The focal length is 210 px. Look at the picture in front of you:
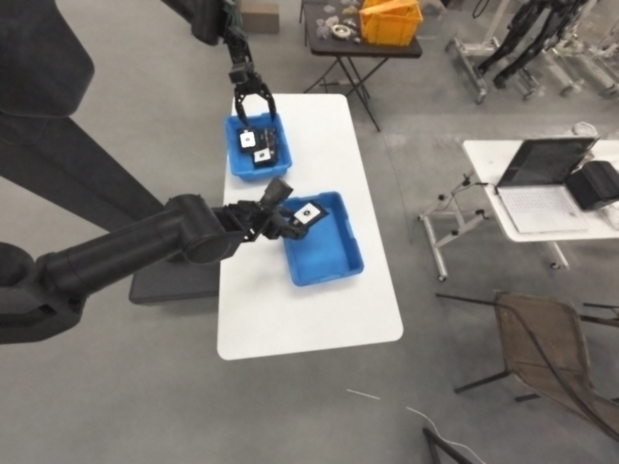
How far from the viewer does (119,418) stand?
1.130 metres

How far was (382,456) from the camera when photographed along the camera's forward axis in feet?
3.736

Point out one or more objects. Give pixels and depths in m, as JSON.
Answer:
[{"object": "laptop", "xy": [538, 203], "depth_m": 0.996}, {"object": "chair", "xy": [556, 343], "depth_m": 1.040}, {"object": "black case", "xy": [604, 188], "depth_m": 0.913}, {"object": "side table", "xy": [373, 51], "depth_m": 1.385}, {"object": "black packet", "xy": [310, 211], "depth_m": 0.672}]

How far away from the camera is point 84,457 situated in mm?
1064

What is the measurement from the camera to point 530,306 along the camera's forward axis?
108.9cm

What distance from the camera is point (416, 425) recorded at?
120.1cm

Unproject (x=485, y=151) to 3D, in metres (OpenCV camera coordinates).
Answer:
(0.934, -0.425, 1.131)

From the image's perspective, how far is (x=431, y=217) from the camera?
1769 mm

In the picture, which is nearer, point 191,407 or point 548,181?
point 548,181

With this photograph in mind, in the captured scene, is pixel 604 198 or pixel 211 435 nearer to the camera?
pixel 604 198

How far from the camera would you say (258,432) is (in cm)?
114.4

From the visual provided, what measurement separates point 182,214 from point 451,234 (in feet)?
4.929

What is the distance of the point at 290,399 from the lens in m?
1.212

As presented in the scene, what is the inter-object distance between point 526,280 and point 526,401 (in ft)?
2.599

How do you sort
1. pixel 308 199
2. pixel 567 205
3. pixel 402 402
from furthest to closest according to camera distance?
1. pixel 402 402
2. pixel 567 205
3. pixel 308 199

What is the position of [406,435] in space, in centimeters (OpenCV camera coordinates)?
(53.7, 112.6, 118.1)

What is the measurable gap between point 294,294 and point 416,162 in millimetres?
1876

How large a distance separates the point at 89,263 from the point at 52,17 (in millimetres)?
431
